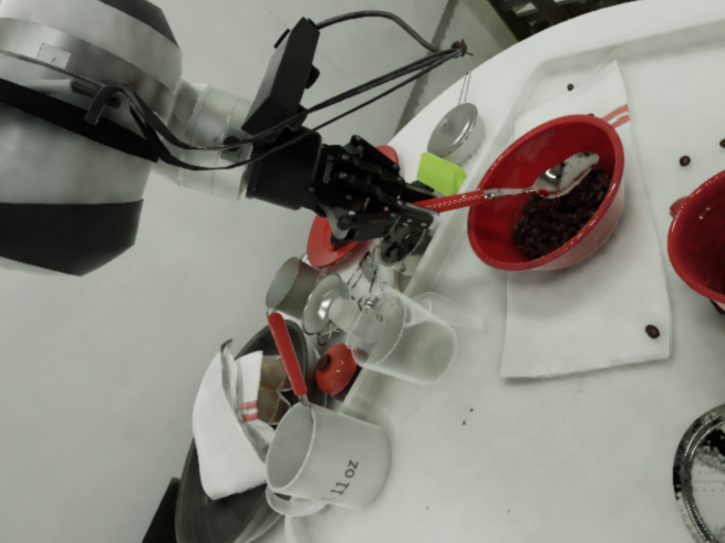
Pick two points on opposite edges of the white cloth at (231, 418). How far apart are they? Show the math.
True span ≈ 19.4 cm
Edges: (220, 346), (243, 490)
Apparent span = √((243 − 220)² + (490 − 346)²) = 146 px
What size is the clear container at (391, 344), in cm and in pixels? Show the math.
True span ≈ 10.8 cm
Edges: (357, 317), (457, 347)
Apparent span = √((457 − 357)² + (347 − 317)²) = 104 px
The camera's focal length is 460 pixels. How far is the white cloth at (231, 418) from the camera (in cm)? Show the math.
Depth = focal length × true span ÷ apparent span = 460 × 19.4 ÷ 146 = 61.1 cm
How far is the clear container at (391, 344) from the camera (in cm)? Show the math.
Depth = focal length × true span ÷ apparent span = 460 × 10.8 ÷ 104 = 47.8 cm
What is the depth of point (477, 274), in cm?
51.0
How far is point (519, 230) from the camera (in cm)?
47.6
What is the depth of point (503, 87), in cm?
68.4
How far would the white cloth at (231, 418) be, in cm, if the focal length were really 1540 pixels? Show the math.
Depth = focal length × true span ÷ apparent span = 1540 × 19.4 ÷ 146 = 204.6 cm
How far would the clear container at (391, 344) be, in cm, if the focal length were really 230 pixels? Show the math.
Depth = focal length × true span ÷ apparent span = 230 × 10.8 ÷ 104 = 23.9 cm
